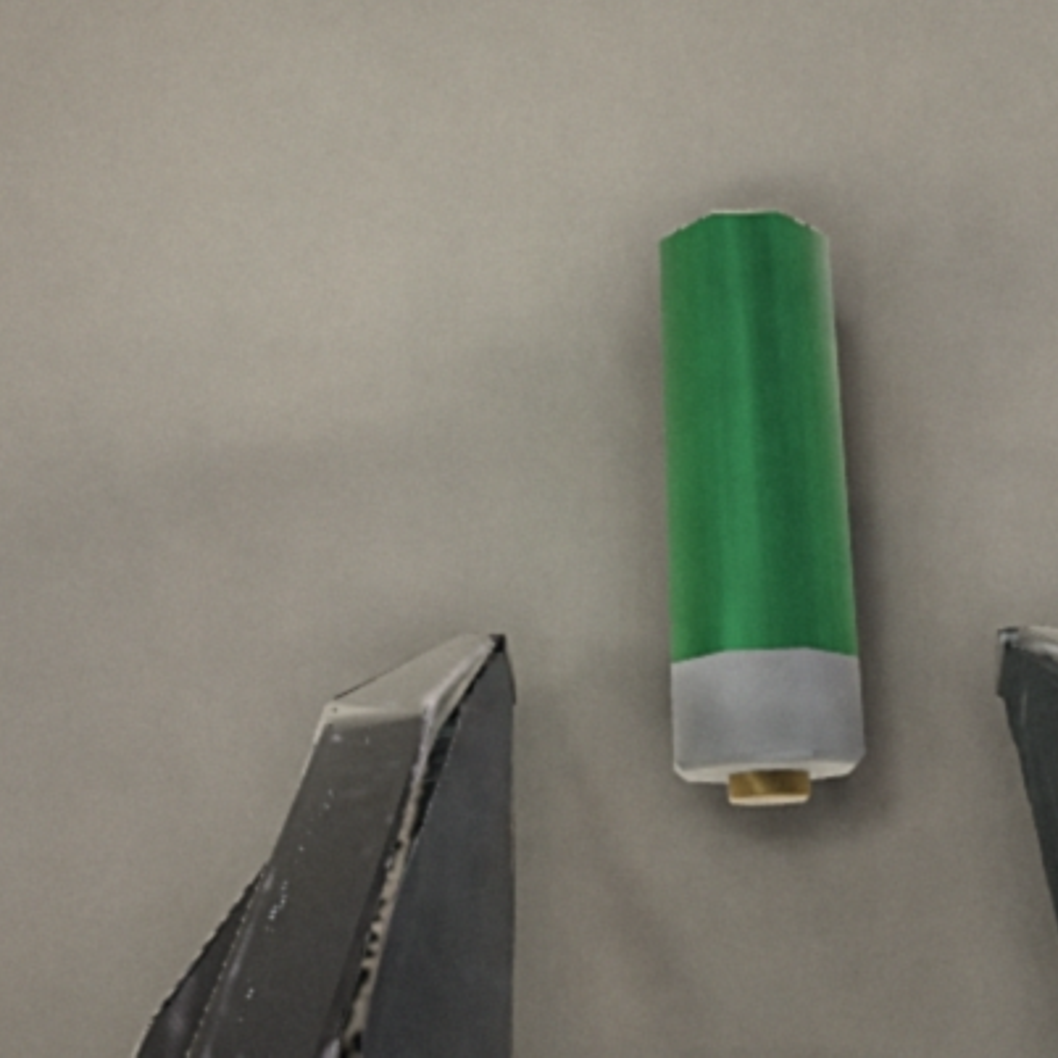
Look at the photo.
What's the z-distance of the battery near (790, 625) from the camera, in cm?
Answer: 9.9
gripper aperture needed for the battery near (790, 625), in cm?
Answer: 1.4
